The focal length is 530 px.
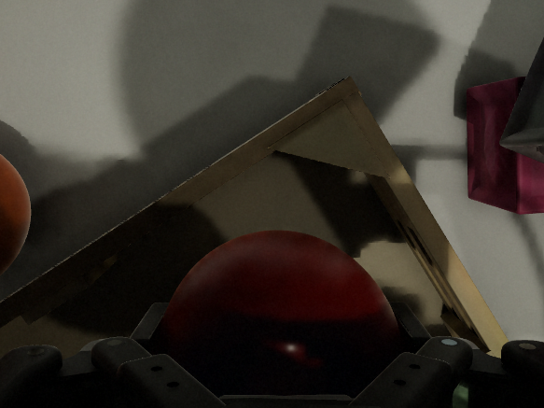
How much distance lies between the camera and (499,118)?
0.758 feet

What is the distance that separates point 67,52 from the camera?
0.254 m

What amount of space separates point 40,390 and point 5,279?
0.529 ft

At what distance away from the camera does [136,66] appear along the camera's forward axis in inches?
10.07

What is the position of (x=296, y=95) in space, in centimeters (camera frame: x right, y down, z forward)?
(1.2, -5.3, 25.9)

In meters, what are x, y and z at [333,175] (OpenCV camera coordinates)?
(0.030, -0.014, 0.260)

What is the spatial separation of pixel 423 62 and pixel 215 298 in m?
0.171

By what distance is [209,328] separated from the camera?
0.143 meters

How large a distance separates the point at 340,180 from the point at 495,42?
0.100 meters

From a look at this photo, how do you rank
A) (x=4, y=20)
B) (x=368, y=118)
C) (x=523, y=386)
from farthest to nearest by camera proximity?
1. (x=4, y=20)
2. (x=368, y=118)
3. (x=523, y=386)

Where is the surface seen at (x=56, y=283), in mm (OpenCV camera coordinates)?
(-87, 32, 216)

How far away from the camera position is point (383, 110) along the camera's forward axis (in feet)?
0.856

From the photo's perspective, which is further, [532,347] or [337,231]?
[337,231]

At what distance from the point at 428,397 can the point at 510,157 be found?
0.150 meters

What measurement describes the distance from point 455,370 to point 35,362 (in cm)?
9.9

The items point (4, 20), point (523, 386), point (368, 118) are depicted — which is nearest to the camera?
point (523, 386)

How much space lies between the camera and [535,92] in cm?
20.1

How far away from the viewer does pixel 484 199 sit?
247 mm

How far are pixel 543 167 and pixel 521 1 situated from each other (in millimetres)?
92

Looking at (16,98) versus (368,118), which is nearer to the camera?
(368,118)

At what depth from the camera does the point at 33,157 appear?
0.857 feet

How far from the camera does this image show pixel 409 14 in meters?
0.255
